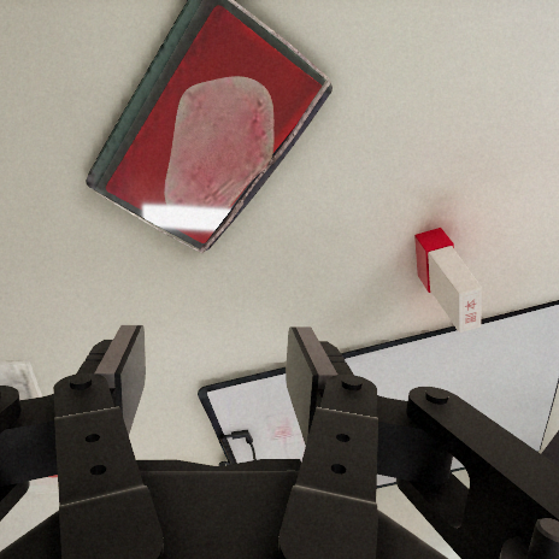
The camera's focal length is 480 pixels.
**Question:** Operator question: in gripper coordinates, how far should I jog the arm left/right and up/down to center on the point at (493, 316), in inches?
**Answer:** right 8.6in; down 2.5in

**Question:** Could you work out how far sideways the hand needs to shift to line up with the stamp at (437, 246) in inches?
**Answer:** right 5.6in

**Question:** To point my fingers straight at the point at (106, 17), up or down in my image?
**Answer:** up

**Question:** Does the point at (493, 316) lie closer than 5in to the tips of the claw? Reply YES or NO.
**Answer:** NO

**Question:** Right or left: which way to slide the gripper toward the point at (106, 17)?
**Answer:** left

